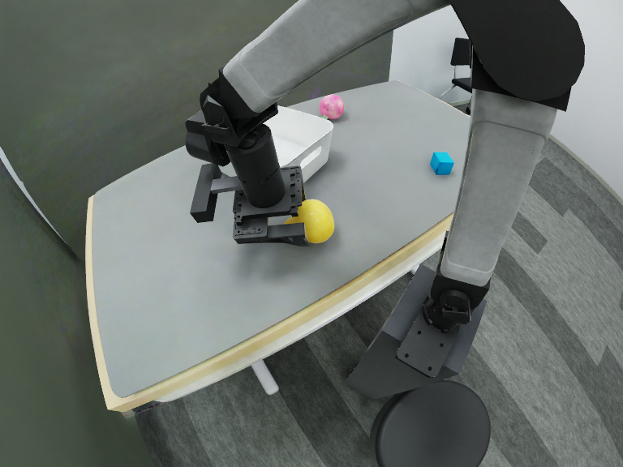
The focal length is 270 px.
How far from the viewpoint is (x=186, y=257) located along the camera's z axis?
1.504 feet

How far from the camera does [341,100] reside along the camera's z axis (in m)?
0.689

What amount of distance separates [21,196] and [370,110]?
49.92 inches

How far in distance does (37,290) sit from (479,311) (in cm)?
115.5

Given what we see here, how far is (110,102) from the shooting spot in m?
0.590

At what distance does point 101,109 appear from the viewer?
583mm

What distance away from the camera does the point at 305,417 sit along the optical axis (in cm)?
90.3

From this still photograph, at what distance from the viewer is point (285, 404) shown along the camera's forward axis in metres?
0.939

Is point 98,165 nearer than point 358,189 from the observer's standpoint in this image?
No

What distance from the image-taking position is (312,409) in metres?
0.924

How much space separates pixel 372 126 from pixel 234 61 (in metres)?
0.592

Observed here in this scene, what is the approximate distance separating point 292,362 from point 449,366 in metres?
0.857

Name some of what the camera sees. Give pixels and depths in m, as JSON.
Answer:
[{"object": "blue cube", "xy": [441, 164], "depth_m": 0.547}, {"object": "pink peach", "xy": [335, 109], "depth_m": 0.686}]

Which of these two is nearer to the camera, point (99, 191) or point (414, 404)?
point (99, 191)

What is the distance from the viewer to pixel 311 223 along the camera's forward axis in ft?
1.361

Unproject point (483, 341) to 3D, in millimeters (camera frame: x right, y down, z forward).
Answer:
(828, 520, 1033)

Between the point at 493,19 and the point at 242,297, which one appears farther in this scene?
the point at 242,297

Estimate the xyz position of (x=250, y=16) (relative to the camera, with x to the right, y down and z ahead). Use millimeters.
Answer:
(-195, -691, 644)
